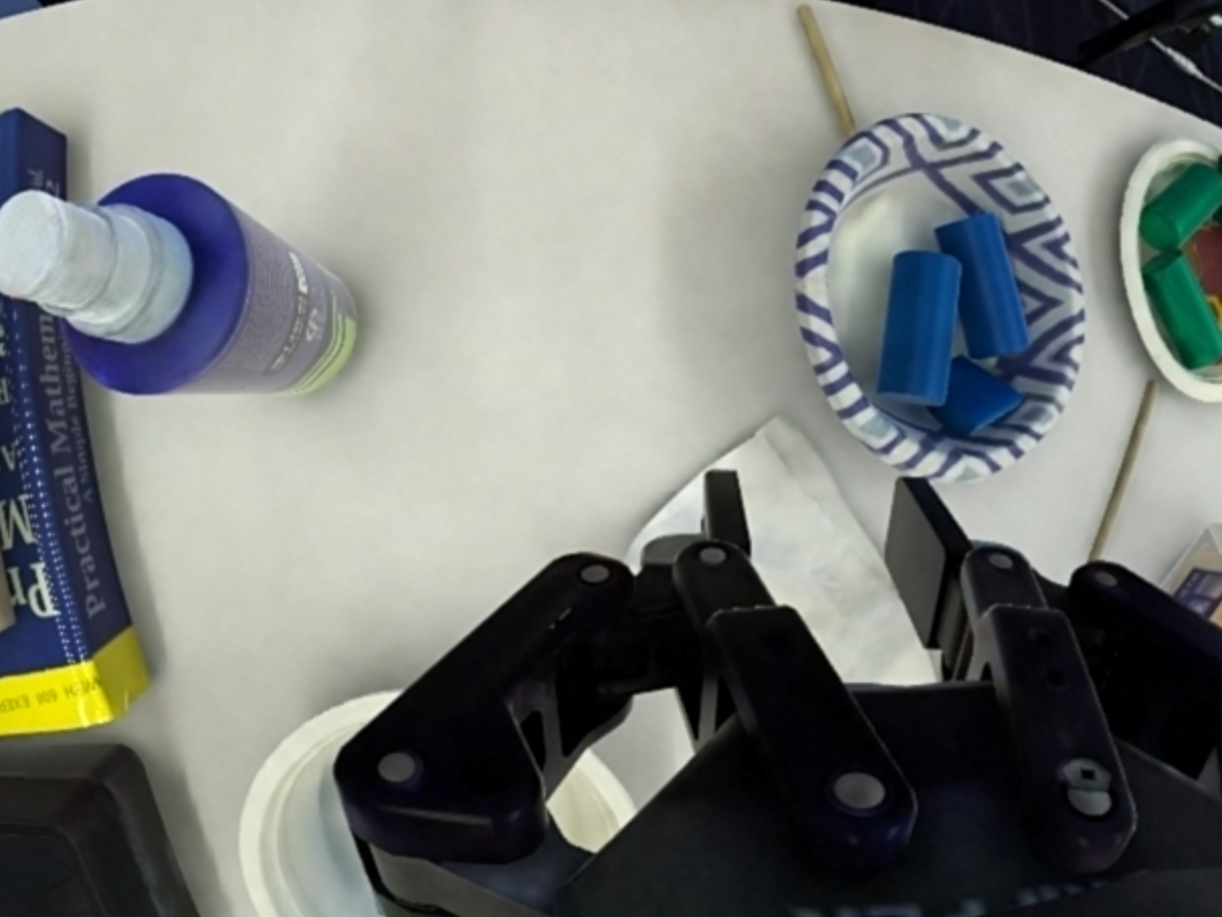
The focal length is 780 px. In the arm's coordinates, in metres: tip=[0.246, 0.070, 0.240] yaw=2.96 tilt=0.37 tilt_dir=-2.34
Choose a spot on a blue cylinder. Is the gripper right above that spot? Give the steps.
Blue cylinder: at (986, 334)
Spot straight below the gripper: (671, 456)
Offset right in the picture ~ 0.129 m
Offset up in the picture ~ 0.057 m
Picture right, in the arm's axes = (cos(yaw), sin(yaw)) = (cos(2.96), sin(2.96)) = (-0.984, 0.181)
Picture up, in the arm's axes = (-sin(yaw), cos(yaw)) = (-0.181, -0.984)
Move = offset right * picture right + offset up * picture up = 0.129 * (-0.984, 0.181) + 0.057 * (-0.181, -0.984) = (-0.137, -0.033) m
Target = tip + move = (0.246, 0.070) + (-0.137, -0.033) = (0.109, 0.037) m
Distance to move = sqrt((-0.137)**2 + (-0.033)**2) = 0.141 m
Lined up (within 0.02 m)? 0.141 >= 0.02, so no
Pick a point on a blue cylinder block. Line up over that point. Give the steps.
Blue cylinder block: at (907, 346)
Spot straight below the gripper: (671, 456)
Offset right in the picture ~ 0.086 m
Offset up in the picture ~ 0.047 m
Picture right, in the arm's axes = (cos(yaw), sin(yaw)) = (cos(2.96), sin(2.96)) = (-0.984, 0.181)
Picture up, in the arm's axes = (-sin(yaw), cos(yaw)) = (-0.181, -0.984)
Move = offset right * picture right + offset up * picture up = 0.086 * (-0.984, 0.181) + 0.047 * (-0.181, -0.984) = (-0.093, -0.031) m
Target = tip + move = (0.246, 0.070) + (-0.093, -0.031) = (0.153, 0.039) m
Distance to move = sqrt((-0.093)**2 + (-0.031)**2) = 0.098 m
Lined up already (within 0.02 m)? 0.098 >= 0.02, so no
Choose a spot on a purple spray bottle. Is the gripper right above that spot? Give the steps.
Purple spray bottle: at (291, 316)
Spot straight below the gripper: (671, 456)
Offset right in the picture ~ -0.126 m
Offset up in the picture ~ 0.044 m
Picture right, in the arm's axes = (cos(yaw), sin(yaw)) = (cos(2.96), sin(2.96)) = (-0.984, 0.181)
Picture up, in the arm's axes = (-sin(yaw), cos(yaw)) = (-0.181, -0.984)
Move = offset right * picture right + offset up * picture up = -0.126 * (-0.984, 0.181) + 0.044 * (-0.181, -0.984) = (0.116, -0.066) m
Target = tip + move = (0.246, 0.070) + (0.116, -0.066) = (0.362, 0.004) m
Distance to move = sqrt(0.116**2 + (-0.066)**2) = 0.133 m
Lined up (within 0.02 m)? 0.133 >= 0.02, so no
